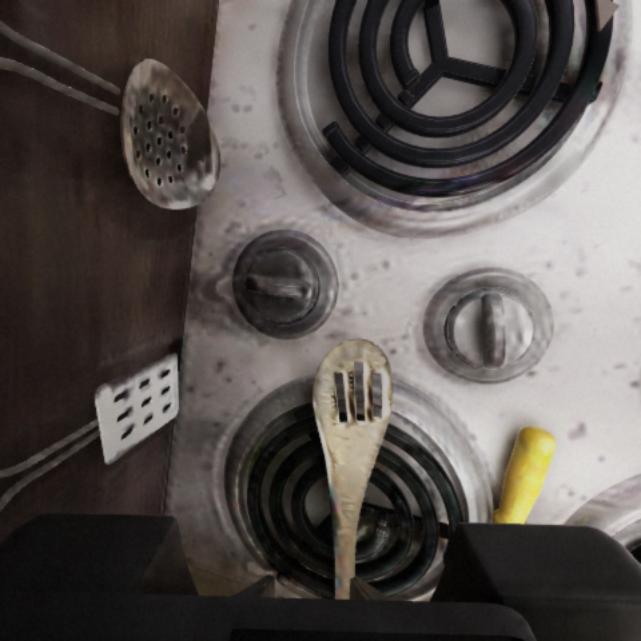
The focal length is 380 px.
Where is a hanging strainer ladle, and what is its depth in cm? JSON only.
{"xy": [204, 144], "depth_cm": 15.7}
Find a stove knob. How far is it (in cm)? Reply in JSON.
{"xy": [472, 323], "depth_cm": 16.2}
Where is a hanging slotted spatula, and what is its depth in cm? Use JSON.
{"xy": [139, 433], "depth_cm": 15.6}
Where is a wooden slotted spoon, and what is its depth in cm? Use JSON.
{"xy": [341, 438], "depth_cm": 17.2}
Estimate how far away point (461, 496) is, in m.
0.181
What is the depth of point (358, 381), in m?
0.181
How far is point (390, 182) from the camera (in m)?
0.152
